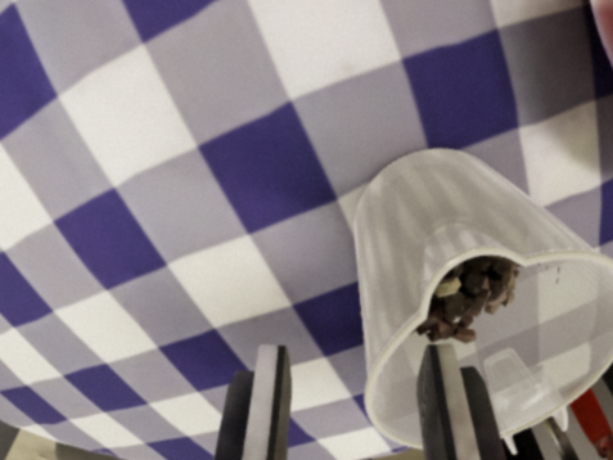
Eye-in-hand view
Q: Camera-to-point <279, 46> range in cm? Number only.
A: 13.7
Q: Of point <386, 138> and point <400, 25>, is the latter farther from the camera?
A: no
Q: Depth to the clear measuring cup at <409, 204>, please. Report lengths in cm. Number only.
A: 12.6
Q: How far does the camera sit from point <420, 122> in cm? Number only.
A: 15.4
